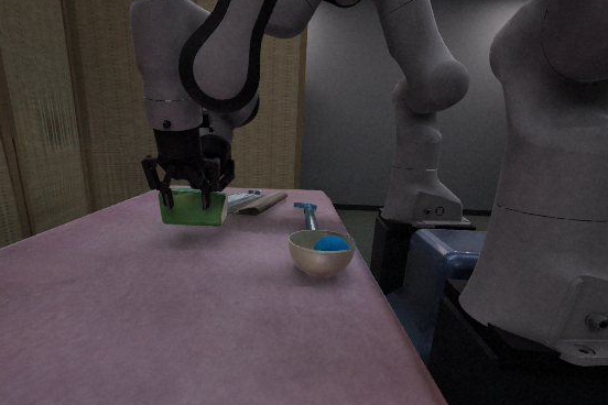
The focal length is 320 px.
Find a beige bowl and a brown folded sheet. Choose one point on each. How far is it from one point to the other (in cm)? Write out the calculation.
Beige bowl: at (315, 262), depth ≈ 49.8 cm
Brown folded sheet: at (261, 205), depth ≈ 95.0 cm
Offset across the image ≈ 15.6 cm
Depth offset = 95.0 - 49.8 = 45.2 cm
Distance = sqrt(offset across the image^2 + depth offset^2) = sqrt(15.6^2 + 45.2^2) = 47.8 cm
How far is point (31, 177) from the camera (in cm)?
104.6
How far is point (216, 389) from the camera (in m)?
0.29
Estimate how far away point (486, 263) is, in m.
0.39
